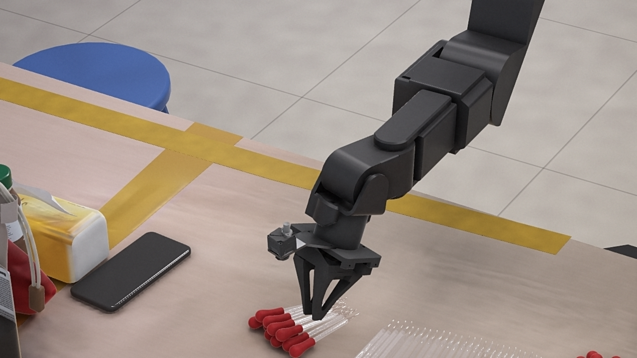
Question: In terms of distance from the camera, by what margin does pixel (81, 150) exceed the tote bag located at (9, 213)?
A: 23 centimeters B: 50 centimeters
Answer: B

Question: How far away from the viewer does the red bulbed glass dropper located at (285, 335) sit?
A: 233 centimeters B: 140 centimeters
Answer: A

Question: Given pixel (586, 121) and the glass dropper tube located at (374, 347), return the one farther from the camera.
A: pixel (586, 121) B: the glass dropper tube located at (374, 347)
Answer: A

